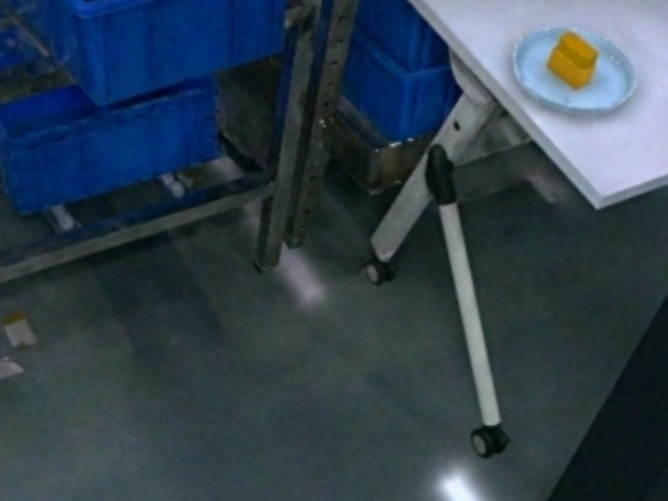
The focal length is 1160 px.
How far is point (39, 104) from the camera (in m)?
2.40
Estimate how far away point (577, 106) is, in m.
1.71
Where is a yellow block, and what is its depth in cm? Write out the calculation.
Pixel: (565, 57)
Opposite edges: (556, 47), (592, 74)
Span in the image = √((592 − 556)² + (74 − 47)²) = 45 px
Physical span ≈ 6.6 cm
Distance = focal length × physical span / span in the image = 1160 × 6.6 / 45 = 170.1 cm
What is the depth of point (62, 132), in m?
2.09
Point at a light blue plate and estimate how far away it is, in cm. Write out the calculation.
Pixel: (538, 48)
Opposite edges: (515, 71), (636, 71)
Span in the image = 636 − 515 = 121 px
Physical span ≈ 18.1 cm
Distance = focal length × physical span / span in the image = 1160 × 18.1 / 121 = 173.5 cm
